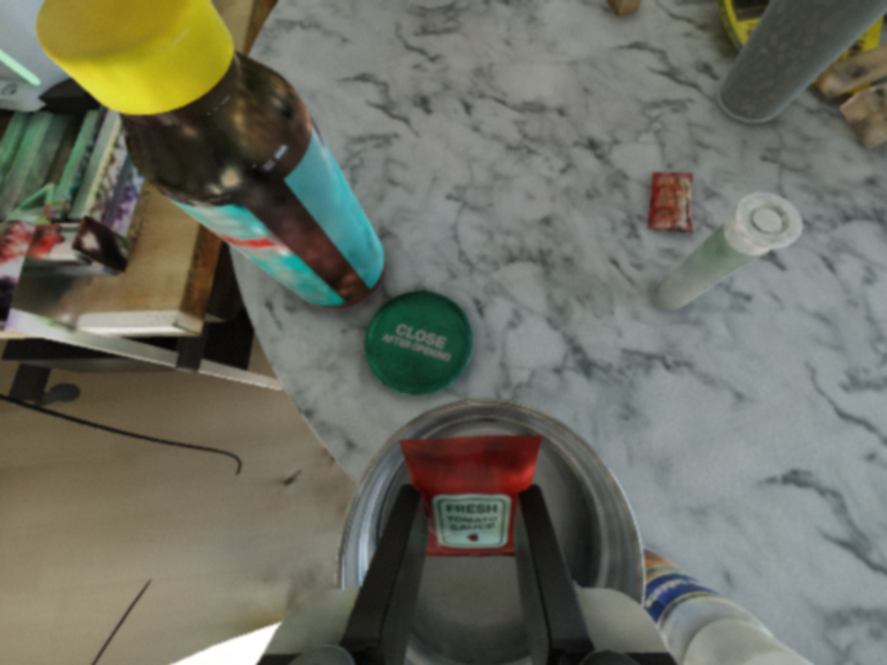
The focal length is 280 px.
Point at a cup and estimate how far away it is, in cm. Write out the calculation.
Location: (757, 92)
Edges: (766, 7), (825, 70)
Apparent size = sqrt((825 - 766)^2 + (70 - 7)^2) = 86 px
True size: about 7.1 cm
Depth = focal length * true size / apparent size = 280 * 7.1 / 86 = 23.1 cm
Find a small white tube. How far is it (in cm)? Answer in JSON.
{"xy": [713, 257], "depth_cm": 17.7}
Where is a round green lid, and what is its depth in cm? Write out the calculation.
Location: (422, 338)
Edges: (381, 381), (457, 305)
Apparent size = sqrt((457 - 381)^2 + (381 - 305)^2) = 107 px
True size: about 8.6 cm
Depth = focal length * true size / apparent size = 280 * 8.6 / 107 = 22.5 cm
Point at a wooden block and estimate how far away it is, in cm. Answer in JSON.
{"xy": [874, 60], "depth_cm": 27.3}
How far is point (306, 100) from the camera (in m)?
0.301
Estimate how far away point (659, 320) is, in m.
0.234
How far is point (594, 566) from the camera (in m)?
0.105
